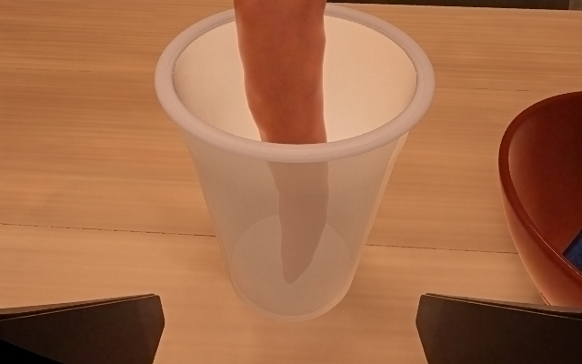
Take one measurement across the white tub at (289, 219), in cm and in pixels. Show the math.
True span ≈ 8.0 cm
Edges: (156, 93), (383, 194)
Apparent span = √((383 − 156)² + (194 − 93)²) = 248 px
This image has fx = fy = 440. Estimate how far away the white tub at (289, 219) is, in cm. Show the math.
Depth = focal length × true span ÷ apparent span = 440 × 8.0 ÷ 248 = 14.2 cm
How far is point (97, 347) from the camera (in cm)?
8.5
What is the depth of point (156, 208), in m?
0.255
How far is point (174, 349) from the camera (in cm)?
19.8
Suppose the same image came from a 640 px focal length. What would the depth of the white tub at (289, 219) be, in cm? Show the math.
Depth = focal length × true span ÷ apparent span = 640 × 8.0 ÷ 248 = 20.6 cm
